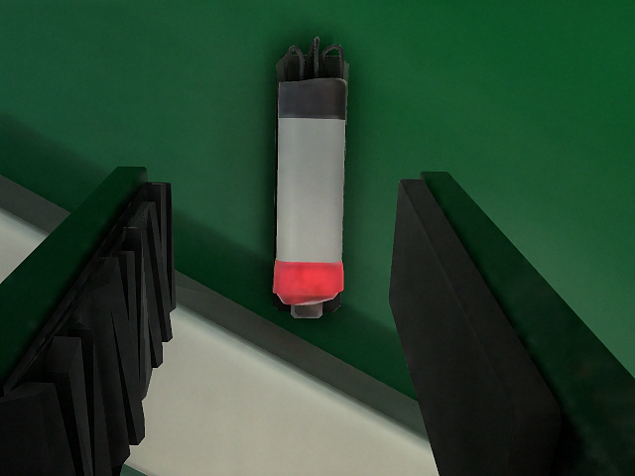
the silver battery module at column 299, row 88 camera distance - 15.1 centimetres
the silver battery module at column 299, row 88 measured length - 7.3 centimetres
